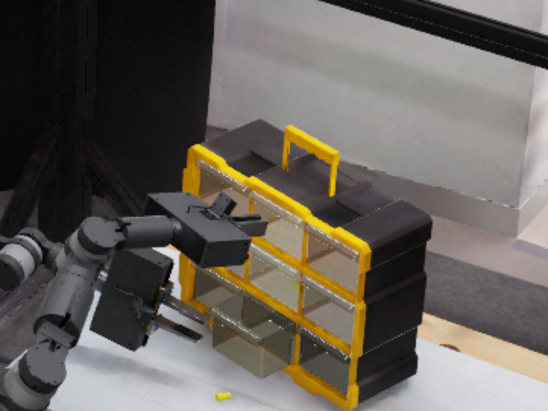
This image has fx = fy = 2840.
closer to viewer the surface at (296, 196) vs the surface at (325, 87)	The surface at (296, 196)
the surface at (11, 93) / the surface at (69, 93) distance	32 centimetres
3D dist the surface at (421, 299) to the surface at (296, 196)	26 centimetres
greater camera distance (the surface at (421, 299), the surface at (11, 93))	The surface at (11, 93)
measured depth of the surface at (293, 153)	449 centimetres
